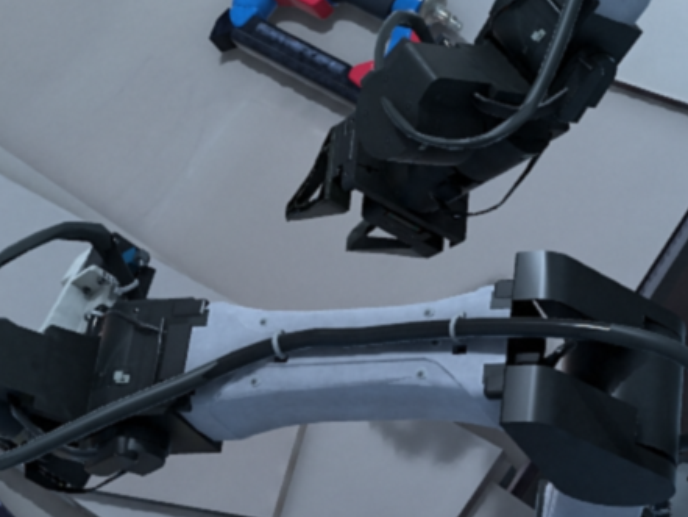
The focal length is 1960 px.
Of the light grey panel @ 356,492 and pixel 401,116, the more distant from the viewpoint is the light grey panel @ 356,492.
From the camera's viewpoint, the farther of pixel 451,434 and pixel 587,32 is pixel 451,434.
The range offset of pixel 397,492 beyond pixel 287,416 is 0.41 m.
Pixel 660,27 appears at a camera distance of 1.55 m.
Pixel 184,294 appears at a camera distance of 1.57 m.
